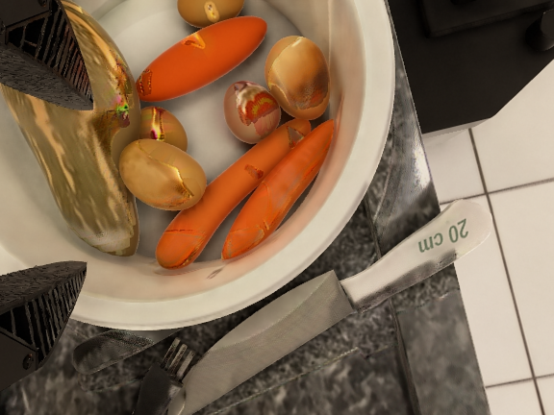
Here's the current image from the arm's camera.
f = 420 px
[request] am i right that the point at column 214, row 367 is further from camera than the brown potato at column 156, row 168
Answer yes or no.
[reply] Yes
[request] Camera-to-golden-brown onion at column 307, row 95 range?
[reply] Roughly 26.6 cm.
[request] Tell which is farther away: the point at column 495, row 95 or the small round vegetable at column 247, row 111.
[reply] The point at column 495, row 95 is the farther one.
